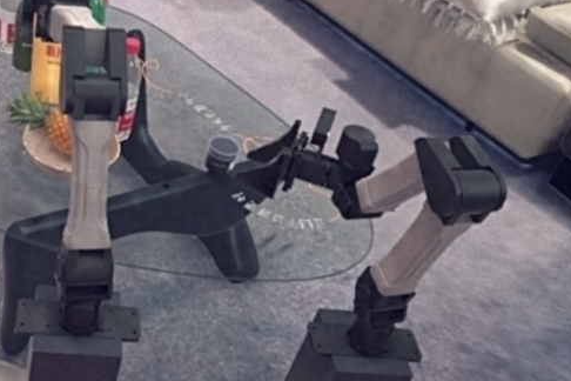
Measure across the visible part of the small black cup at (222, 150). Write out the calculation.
Real size ≈ 8.7 cm
Opposite edges: (215, 173), (228, 135)
Apparent size = √((228 − 215)² + (173 − 135)²) = 40 px
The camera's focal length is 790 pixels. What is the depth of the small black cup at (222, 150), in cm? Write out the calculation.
Depth = focal length × real size ÷ apparent size = 790 × 8.7 ÷ 40 = 171.8 cm
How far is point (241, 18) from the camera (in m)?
3.057
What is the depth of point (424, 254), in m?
1.189
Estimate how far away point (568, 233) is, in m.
2.432
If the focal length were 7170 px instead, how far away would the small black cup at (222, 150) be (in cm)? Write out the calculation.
Depth = focal length × real size ÷ apparent size = 7170 × 8.7 ÷ 40 = 1559.5 cm
